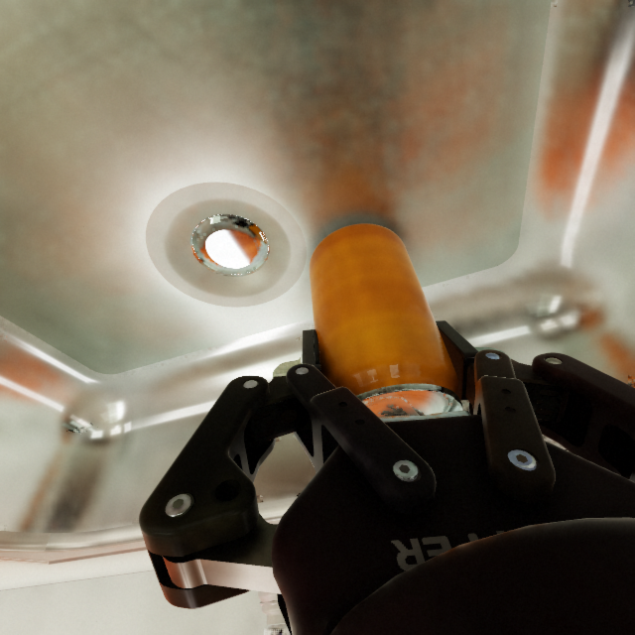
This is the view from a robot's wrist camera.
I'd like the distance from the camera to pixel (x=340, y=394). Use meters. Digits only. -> 0.099
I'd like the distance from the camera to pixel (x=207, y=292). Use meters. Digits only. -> 0.219
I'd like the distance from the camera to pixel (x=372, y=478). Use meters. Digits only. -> 0.074
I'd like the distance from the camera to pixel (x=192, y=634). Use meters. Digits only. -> 0.323
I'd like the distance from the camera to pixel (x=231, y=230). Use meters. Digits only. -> 0.191
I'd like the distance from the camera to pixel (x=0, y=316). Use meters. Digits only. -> 0.218
